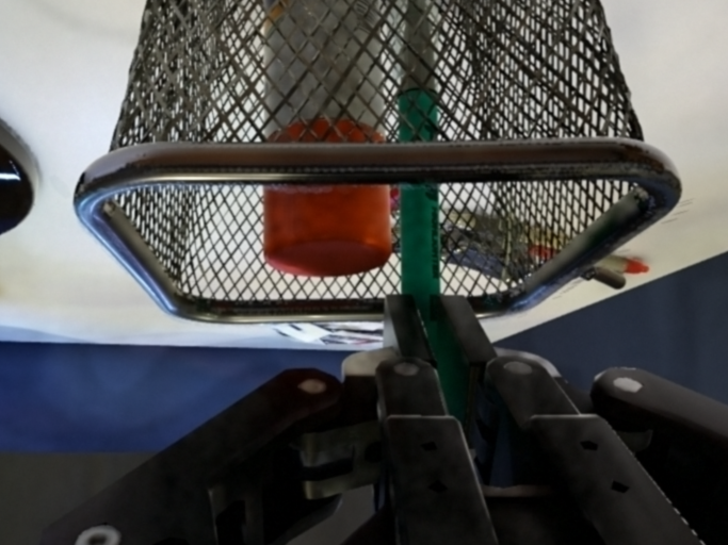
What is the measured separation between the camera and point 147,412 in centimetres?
74.4

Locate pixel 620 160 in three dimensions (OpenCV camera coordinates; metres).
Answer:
(0.036, -0.016, 0.096)

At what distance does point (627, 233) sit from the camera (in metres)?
0.12

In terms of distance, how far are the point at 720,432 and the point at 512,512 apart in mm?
40

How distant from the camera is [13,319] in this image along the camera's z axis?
0.62 m

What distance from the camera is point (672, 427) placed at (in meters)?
0.11

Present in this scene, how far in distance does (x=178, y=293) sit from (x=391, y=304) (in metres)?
0.06

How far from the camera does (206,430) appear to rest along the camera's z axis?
0.10 metres

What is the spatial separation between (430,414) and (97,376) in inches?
28.20

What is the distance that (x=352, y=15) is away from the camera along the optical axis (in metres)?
0.14

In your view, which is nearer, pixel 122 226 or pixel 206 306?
pixel 122 226

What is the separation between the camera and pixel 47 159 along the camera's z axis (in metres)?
0.31

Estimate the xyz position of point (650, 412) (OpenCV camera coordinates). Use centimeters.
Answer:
(4.9, 2.4, 11.5)

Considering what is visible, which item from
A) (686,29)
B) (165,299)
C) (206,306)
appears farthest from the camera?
(686,29)

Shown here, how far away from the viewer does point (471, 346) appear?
0.14 m

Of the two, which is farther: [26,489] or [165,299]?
[26,489]

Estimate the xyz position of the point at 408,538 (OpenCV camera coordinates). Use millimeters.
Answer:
(5, 32, 77)

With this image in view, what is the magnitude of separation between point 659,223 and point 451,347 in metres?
0.34

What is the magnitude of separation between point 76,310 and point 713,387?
2.907ft

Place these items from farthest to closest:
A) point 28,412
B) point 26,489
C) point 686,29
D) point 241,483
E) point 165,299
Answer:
point 28,412 > point 26,489 > point 686,29 > point 165,299 > point 241,483

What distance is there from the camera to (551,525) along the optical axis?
0.297ft

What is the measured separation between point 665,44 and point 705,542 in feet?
0.66

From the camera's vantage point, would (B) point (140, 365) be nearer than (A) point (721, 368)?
Yes
